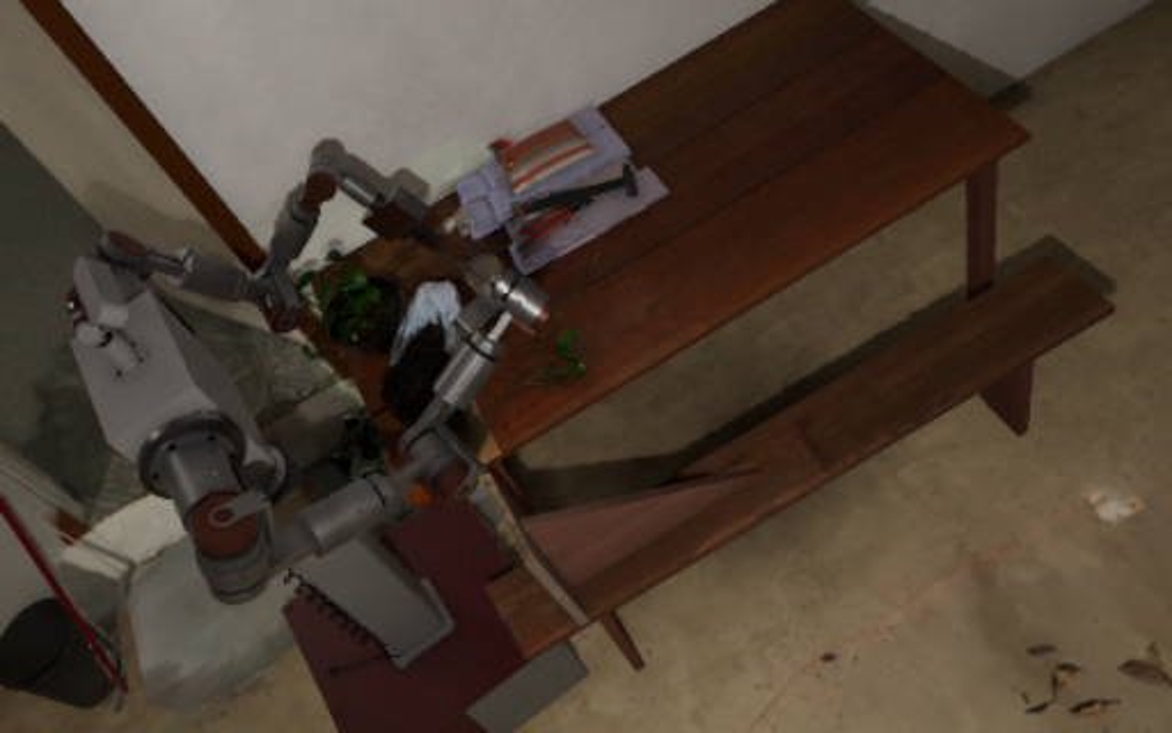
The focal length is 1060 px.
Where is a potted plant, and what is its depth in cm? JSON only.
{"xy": [378, 314], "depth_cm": 254.2}
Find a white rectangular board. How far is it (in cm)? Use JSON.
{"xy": [532, 259], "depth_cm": 257.6}
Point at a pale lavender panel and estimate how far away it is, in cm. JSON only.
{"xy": [600, 138], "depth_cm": 273.9}
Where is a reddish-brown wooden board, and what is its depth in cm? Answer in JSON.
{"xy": [596, 532], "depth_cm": 234.5}
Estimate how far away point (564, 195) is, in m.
2.630
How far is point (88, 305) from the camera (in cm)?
165.6
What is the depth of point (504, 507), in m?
2.178
